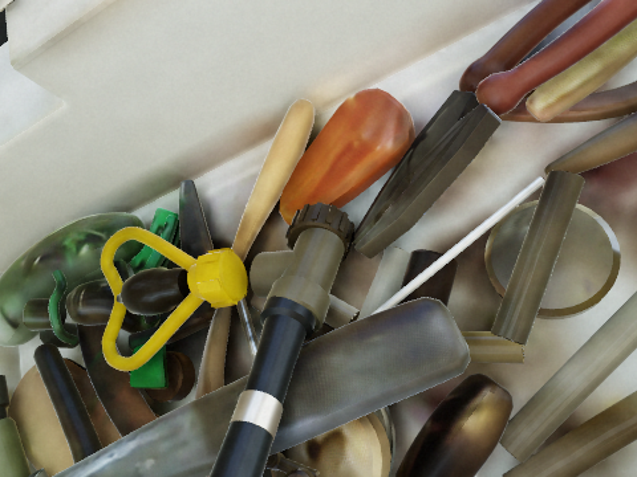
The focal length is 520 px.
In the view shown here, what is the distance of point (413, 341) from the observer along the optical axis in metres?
0.219

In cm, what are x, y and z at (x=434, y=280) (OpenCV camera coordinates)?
(5.5, 2.0, 25.2)

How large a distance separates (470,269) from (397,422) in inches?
3.36

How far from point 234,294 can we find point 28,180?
0.477 feet

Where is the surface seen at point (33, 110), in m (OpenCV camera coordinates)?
(-0.146, -0.066, 0.254)

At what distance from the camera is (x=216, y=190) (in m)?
0.340

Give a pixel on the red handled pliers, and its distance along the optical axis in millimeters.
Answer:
(420, 167), 267 millimeters

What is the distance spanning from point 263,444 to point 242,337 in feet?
0.385

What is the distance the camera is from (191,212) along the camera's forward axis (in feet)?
1.052

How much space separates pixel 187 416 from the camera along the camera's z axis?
0.792ft

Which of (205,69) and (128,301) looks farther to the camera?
(128,301)

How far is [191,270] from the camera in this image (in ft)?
0.877

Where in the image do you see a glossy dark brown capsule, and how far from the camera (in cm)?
(471,404), 23.0 cm

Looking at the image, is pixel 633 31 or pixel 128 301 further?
pixel 128 301

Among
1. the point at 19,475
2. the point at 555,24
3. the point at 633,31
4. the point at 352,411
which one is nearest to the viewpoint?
the point at 352,411

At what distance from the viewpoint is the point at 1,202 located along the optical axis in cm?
30.3

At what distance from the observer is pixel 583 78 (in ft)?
0.814

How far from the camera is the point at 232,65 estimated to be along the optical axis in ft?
0.851

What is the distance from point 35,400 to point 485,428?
27.3 cm
